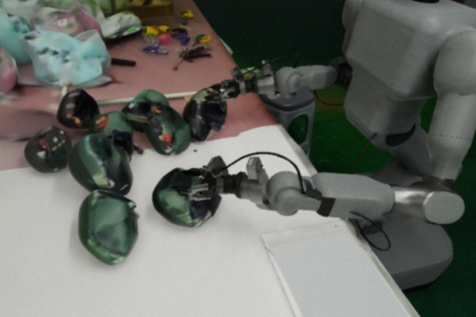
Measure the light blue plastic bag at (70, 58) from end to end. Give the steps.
Real span ≈ 35.5 cm
Endpoints: (31, 58), (110, 58)
Span in the image = 110 − 31 = 79 px
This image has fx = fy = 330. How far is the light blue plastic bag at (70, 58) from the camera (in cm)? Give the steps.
Depth = focal length × real span / span in the image = 330 × 35.5 / 79 = 148.3 cm
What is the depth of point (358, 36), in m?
1.00
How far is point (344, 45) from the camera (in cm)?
123.4
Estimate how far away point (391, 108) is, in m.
0.97
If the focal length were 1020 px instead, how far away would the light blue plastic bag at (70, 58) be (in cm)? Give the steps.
Depth = focal length × real span / span in the image = 1020 × 35.5 / 79 = 458.4 cm
